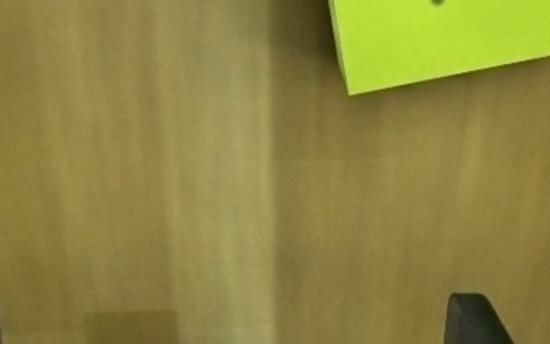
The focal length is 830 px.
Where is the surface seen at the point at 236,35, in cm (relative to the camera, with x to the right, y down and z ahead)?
(-0.9, -3.1, 18.6)

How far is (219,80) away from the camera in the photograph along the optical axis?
0.192 metres

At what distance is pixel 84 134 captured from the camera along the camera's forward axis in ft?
0.645

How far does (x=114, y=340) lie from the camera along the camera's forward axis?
0.231 m

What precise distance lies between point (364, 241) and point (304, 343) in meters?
0.038

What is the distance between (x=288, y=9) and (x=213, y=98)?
0.091 feet

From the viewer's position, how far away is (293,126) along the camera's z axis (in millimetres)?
199

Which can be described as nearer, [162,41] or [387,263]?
[162,41]

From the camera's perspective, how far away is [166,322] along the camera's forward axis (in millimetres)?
229

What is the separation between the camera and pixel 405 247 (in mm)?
221

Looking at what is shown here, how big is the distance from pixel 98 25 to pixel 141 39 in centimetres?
1.0

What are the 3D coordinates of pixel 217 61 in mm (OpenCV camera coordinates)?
(-13, -25, 189)

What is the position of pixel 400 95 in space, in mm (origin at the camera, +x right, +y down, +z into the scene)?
(29, -18, 197)

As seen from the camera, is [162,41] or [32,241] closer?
[162,41]

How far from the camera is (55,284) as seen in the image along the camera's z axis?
0.721ft

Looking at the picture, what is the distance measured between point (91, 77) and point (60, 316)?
73 millimetres

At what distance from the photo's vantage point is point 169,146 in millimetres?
200

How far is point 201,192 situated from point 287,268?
33mm

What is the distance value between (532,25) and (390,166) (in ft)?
0.168

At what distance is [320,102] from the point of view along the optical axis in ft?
0.645

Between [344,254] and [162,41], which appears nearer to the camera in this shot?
[162,41]
